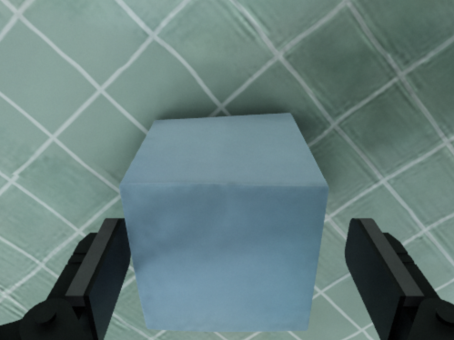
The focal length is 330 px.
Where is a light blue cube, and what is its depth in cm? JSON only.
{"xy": [207, 209], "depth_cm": 11.3}
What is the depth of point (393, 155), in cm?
18.2
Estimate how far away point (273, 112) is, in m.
0.171
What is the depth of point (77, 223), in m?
0.197
